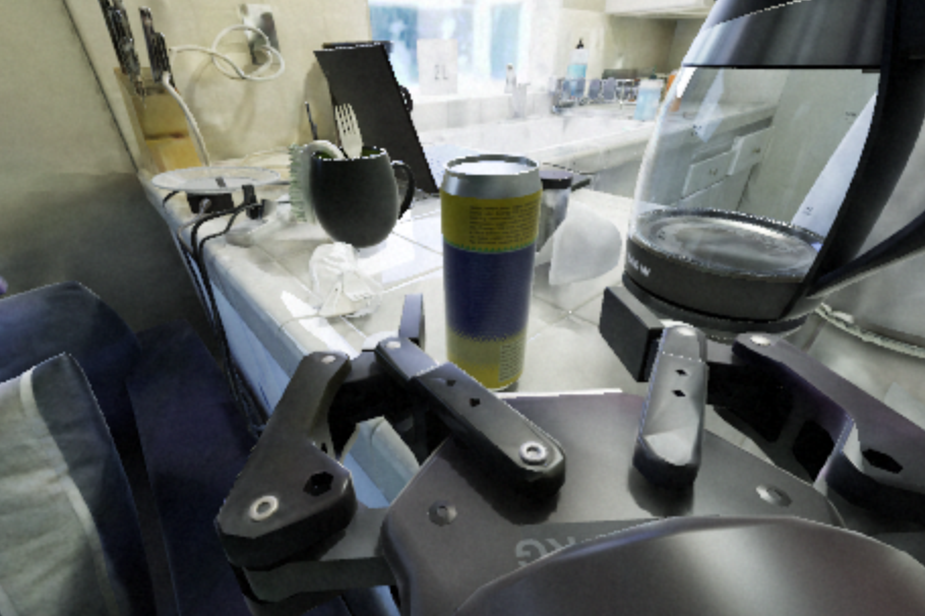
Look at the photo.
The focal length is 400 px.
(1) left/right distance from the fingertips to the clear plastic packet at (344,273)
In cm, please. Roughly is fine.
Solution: 13 centimetres left
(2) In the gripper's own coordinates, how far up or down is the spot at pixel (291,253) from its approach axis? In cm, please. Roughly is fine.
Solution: 8 centimetres down
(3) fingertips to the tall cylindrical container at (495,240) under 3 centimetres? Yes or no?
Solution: No
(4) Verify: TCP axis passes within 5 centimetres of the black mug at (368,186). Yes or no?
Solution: No
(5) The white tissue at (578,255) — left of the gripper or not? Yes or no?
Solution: No
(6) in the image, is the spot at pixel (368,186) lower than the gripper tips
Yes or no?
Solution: No
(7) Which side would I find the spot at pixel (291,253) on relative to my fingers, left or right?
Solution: Left
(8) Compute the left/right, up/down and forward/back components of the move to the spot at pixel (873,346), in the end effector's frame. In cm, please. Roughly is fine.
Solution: 30 centimetres right; 9 centimetres down; 10 centimetres forward
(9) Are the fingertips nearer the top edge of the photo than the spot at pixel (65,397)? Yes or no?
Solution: Yes
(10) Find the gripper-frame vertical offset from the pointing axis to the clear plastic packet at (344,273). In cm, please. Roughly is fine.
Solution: 7 centimetres down
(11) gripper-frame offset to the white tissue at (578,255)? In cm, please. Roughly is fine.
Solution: 9 centimetres right; 3 centimetres down; 17 centimetres forward
